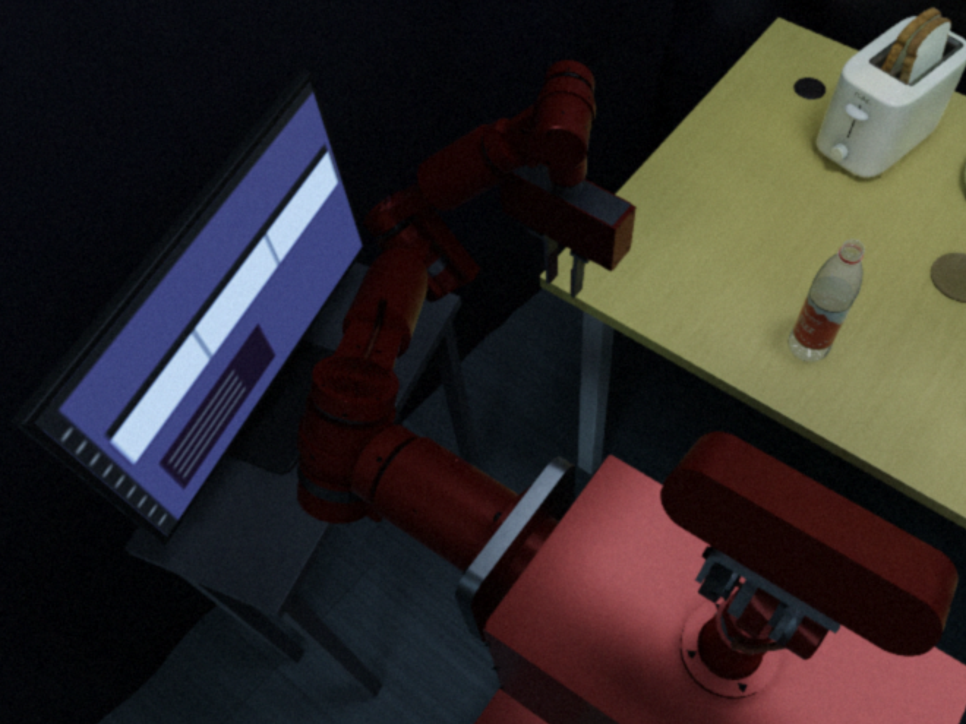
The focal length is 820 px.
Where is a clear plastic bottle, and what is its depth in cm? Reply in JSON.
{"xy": [830, 309], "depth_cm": 111.1}
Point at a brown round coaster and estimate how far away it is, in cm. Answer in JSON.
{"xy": [952, 283], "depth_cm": 129.4}
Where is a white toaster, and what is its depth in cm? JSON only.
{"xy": [870, 135], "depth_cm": 131.9}
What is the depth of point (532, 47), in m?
1.589
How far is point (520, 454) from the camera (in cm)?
199.9
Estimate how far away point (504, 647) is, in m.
0.583
